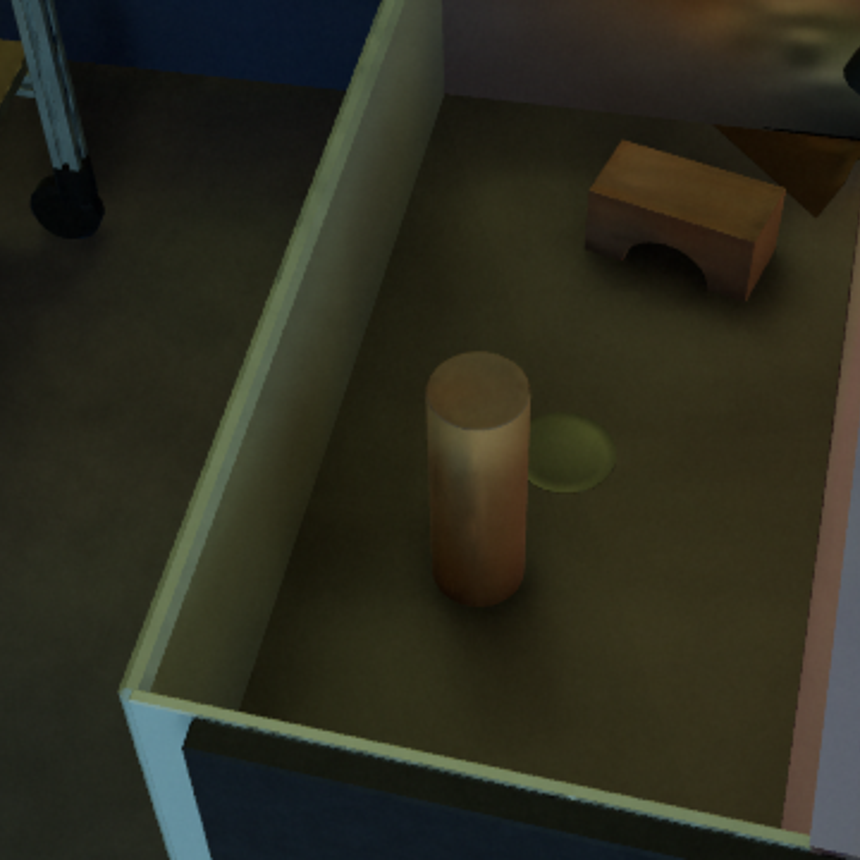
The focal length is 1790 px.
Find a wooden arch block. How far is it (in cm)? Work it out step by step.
Location: (662, 187)
Endpoints: (587, 192), (775, 248)
Span in pixels = √((775 − 587)² + (248 − 192)²) = 196 px
Actual span ≈ 6.9 cm
Distance = focal length × actual span ÷ span in pixels = 1790 × 6.9 ÷ 196 = 63.0 cm
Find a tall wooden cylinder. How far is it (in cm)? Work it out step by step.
Location: (469, 529)
Endpoints: (427, 478), (527, 478)
Span in pixels = 527 − 427 = 100 px
Actual span ≈ 2.9 cm
Distance = focal length × actual span ÷ span in pixels = 1790 × 2.9 ÷ 100 = 51.9 cm
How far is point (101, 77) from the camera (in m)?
1.434
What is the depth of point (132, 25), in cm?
140.1
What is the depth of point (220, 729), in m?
0.440
